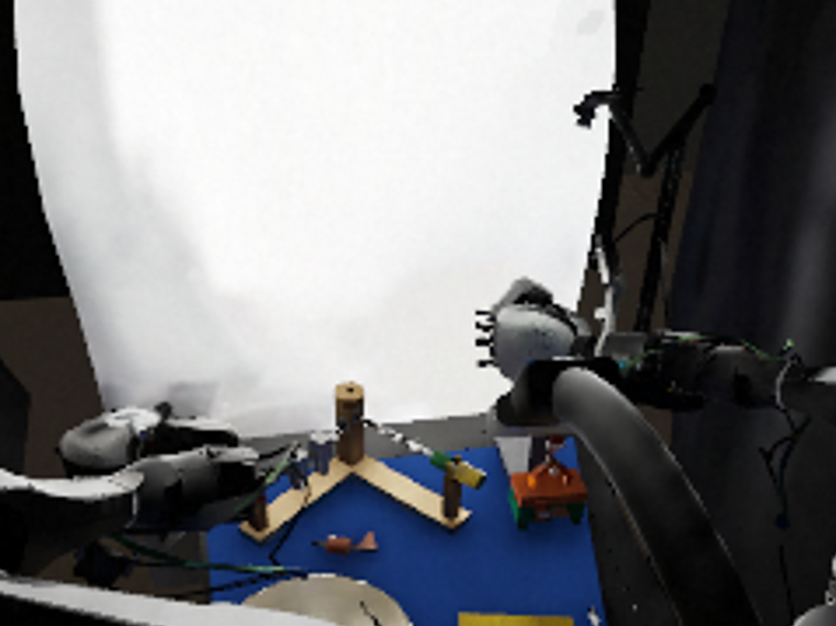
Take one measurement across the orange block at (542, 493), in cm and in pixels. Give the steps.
Physical size: about 9.4 cm
Edges: (508, 497), (587, 489)
Size in the image = sqrt((587 - 508)^2 + (497 - 489)^2) = 79 px
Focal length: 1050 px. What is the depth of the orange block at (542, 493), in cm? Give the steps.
Depth = focal length * physical size / size in the image = 1050 * 9.4 / 79 = 124.9 cm
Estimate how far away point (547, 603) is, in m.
1.161
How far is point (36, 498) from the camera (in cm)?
68.7
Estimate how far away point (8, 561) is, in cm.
72.1
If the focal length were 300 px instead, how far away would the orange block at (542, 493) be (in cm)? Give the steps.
Depth = focal length * physical size / size in the image = 300 * 9.4 / 79 = 35.7 cm
